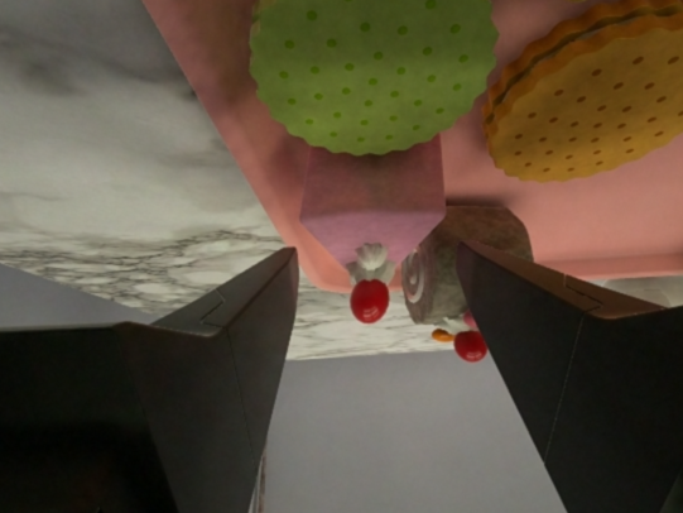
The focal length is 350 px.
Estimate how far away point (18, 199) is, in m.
0.128
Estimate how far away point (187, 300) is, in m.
0.247
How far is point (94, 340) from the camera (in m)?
0.034
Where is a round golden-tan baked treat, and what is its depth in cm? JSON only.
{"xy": [593, 78], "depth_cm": 7.4}
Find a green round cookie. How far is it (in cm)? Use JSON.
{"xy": [414, 61], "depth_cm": 6.6}
